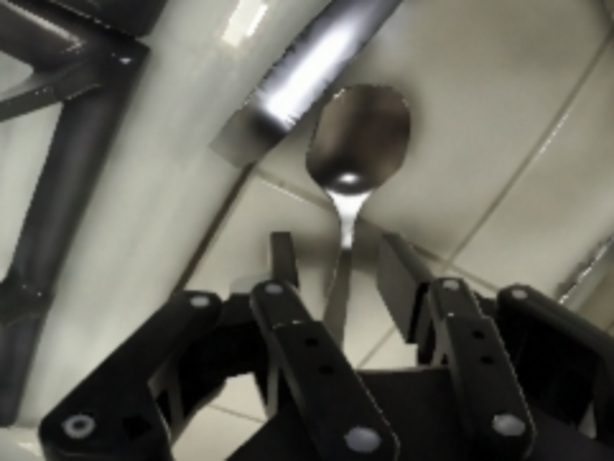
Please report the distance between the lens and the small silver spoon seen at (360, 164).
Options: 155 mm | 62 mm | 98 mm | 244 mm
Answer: 155 mm
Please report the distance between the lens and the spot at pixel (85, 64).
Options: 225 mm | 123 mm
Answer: 123 mm
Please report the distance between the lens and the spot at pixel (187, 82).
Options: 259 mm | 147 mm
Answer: 147 mm
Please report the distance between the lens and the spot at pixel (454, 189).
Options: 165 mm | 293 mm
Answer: 165 mm
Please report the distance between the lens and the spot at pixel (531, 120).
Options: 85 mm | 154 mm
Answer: 154 mm
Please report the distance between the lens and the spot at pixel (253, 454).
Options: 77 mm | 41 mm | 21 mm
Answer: 77 mm
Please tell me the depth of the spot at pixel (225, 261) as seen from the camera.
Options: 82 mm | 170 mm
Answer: 170 mm
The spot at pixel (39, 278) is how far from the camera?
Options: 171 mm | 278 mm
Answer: 171 mm
